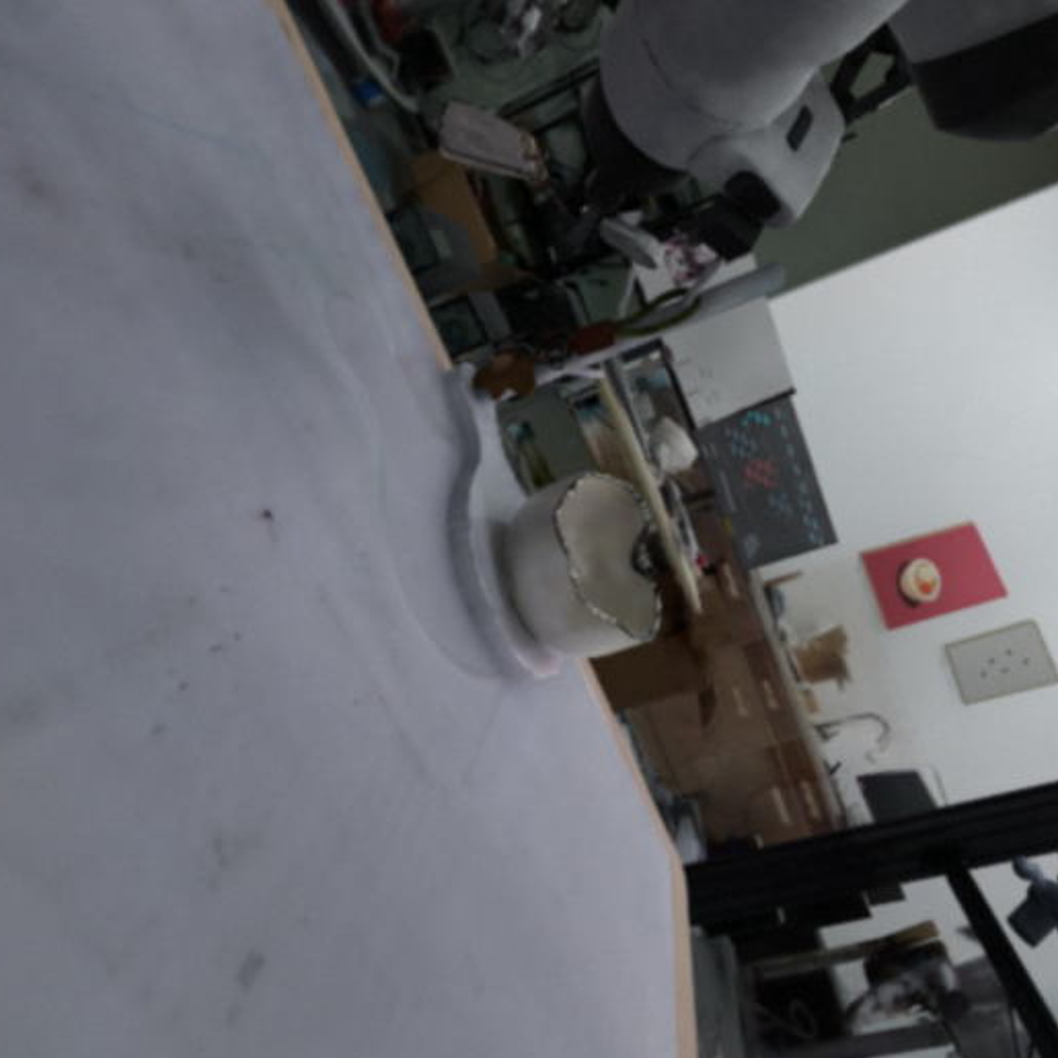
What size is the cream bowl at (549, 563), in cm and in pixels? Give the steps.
True span ≈ 12.1 cm
Edges: (568, 476), (591, 657)
Apparent span = √((591 − 568)² + (657 − 476)²) = 182 px
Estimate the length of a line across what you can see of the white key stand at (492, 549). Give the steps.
True span ≈ 23.8 cm
Edges: (449, 370), (525, 682)
Apparent span = √((525 − 449)² + (682 − 370)²) = 321 px
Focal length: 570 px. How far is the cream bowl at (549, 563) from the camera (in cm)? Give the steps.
Distance from the camera = focal length × true span / apparent span = 570 × 12.1 / 182 = 37.9 cm
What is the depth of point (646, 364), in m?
1.777
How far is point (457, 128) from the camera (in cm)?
41.4
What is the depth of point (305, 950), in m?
0.180
